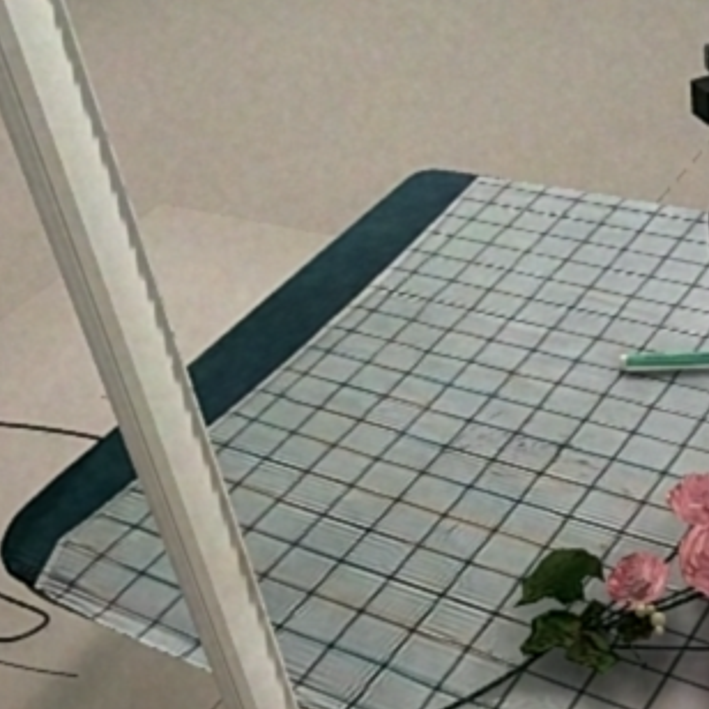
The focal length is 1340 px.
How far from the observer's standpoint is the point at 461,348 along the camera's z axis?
4.220 ft

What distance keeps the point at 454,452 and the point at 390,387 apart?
4.80 inches

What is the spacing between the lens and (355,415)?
1232 millimetres

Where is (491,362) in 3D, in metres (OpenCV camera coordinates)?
(0.129, 0.008, 1.258)

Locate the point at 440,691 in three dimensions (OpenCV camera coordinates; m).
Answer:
(0.061, 0.238, 0.947)

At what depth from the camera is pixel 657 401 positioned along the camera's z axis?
1.162 meters

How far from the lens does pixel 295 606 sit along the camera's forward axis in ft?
3.433

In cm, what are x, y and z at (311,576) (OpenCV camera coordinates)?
(-3.3, 17.6, 107.0)

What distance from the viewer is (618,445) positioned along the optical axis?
3.691ft

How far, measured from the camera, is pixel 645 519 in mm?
1046

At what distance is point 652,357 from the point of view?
1.191 metres

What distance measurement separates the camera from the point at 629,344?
124.0 cm

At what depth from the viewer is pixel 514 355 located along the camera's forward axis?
4.135ft
